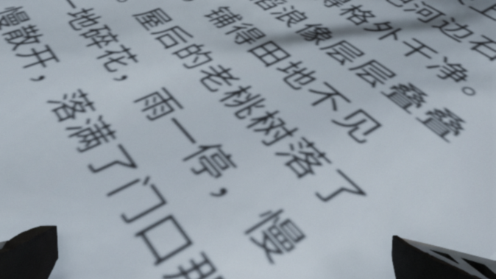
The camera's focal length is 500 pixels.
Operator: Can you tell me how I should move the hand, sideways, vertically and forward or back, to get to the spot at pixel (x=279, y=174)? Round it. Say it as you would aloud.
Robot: Right by two centimetres, up by one centimetre and forward by four centimetres.
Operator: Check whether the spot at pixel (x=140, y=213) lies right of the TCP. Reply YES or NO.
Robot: NO.
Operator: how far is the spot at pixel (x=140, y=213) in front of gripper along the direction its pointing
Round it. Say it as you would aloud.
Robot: Three centimetres.
